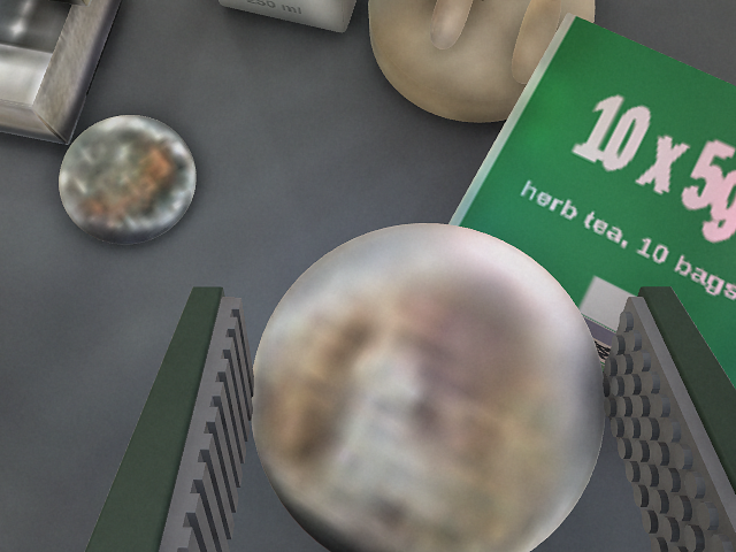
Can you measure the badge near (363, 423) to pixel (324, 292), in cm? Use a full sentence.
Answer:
The distance separating the badge near (363, 423) and pixel (324, 292) is roughly 2.3 cm.
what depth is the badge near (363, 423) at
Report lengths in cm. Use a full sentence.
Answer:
In this image, the depth of the badge near (363, 423) is roughly 11.1 cm.
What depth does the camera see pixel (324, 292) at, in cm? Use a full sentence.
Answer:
The range from the camera to pixel (324, 292) is 11.5 cm.
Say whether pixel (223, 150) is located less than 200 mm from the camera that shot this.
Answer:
No
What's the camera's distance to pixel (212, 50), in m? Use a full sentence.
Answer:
In this image, the depth of pixel (212, 50) is roughly 0.264 m.
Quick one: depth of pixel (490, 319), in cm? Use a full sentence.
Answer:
Pixel (490, 319) has a depth from the camera of 11.2 cm.
